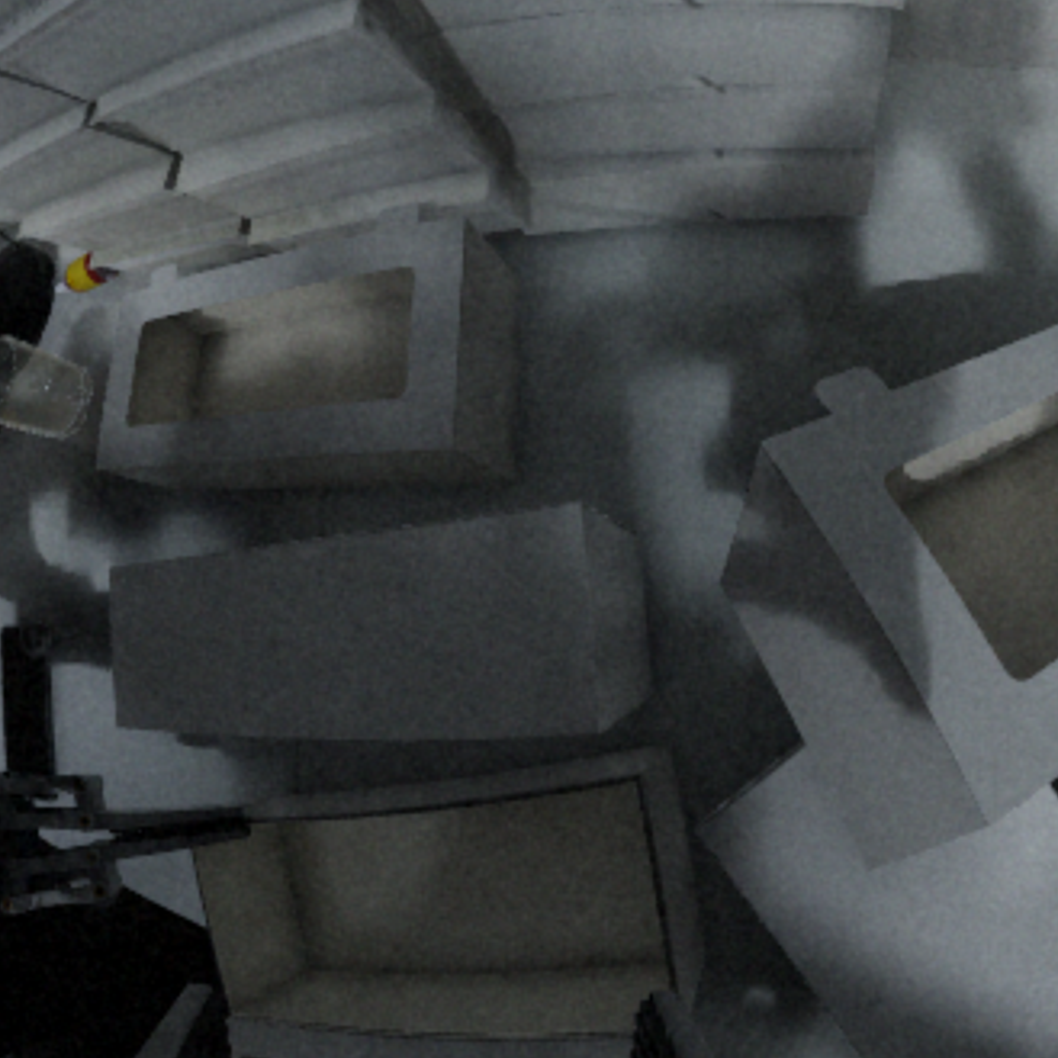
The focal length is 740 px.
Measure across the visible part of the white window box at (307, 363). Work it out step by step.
Actual span ≈ 14.3 cm
Edges: (304, 248), (312, 488)
Span in pixels = √((312 − 304)² + (488 − 248)²) = 240 px
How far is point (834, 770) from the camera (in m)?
0.209
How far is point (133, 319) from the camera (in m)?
0.448
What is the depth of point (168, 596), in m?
0.345
